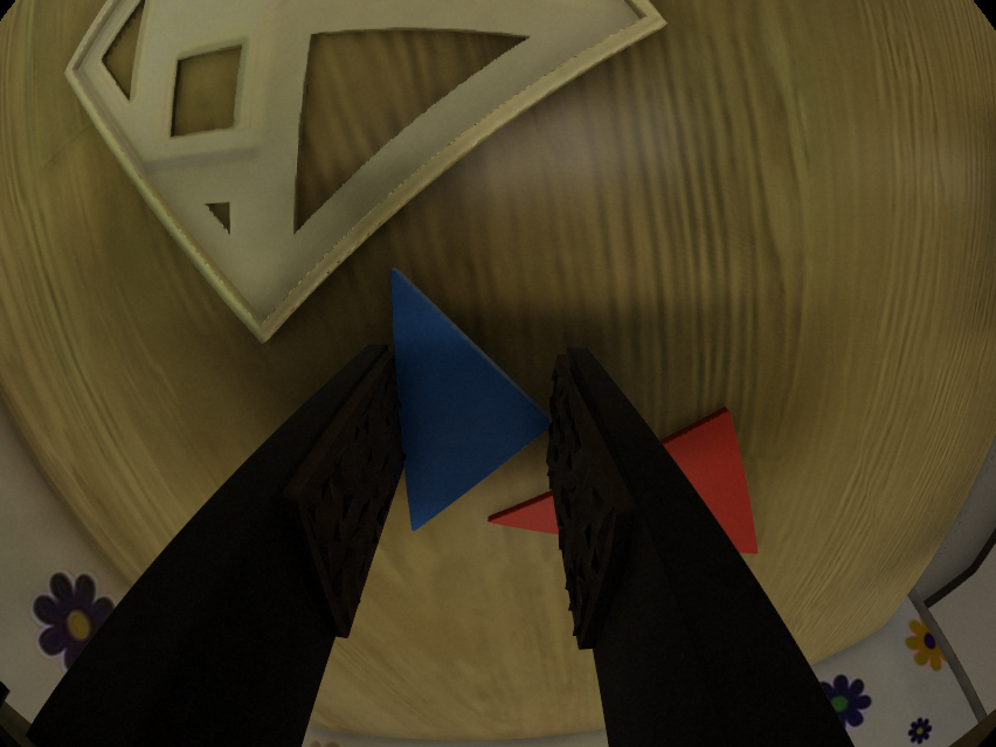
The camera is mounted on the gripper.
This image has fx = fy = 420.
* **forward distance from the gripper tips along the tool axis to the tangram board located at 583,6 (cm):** 2.0
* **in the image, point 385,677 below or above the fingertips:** below
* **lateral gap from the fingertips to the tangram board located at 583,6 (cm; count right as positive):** 2.3
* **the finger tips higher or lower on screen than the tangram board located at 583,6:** lower
